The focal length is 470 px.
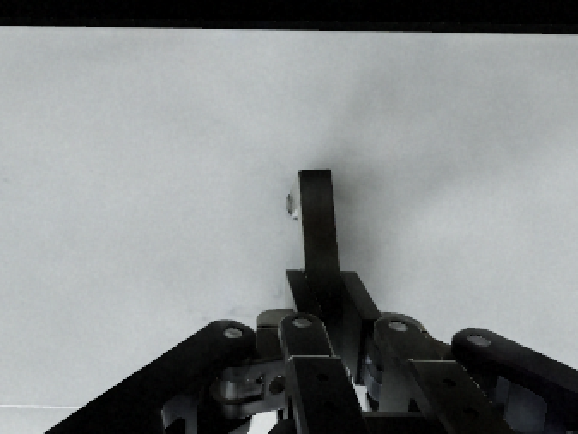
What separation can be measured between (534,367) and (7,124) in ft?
0.674

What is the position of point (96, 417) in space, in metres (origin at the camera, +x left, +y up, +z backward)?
(0.036, -0.037, -0.084)

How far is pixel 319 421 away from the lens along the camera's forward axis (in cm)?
8.4

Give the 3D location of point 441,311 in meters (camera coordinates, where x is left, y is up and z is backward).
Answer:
(-0.059, -0.037, -0.197)

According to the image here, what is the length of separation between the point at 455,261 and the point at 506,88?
0.081 meters

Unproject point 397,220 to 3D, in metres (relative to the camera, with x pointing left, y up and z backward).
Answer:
(-0.043, -0.001, -0.201)

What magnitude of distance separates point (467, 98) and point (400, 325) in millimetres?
126

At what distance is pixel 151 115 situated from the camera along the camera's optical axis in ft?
0.645

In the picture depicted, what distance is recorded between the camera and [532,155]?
21.3 centimetres

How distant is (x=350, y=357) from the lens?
0.483 ft

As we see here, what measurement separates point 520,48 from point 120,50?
0.584 feet

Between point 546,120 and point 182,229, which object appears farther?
point 546,120

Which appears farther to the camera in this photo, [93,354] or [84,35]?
[84,35]

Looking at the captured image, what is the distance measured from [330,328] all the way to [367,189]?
68mm

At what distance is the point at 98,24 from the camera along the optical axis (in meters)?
0.221

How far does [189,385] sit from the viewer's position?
3.86 inches

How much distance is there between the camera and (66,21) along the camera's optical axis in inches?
8.63

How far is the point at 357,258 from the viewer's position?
19.6 centimetres

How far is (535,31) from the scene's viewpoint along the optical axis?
245mm

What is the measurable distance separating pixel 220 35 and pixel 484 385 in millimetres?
168
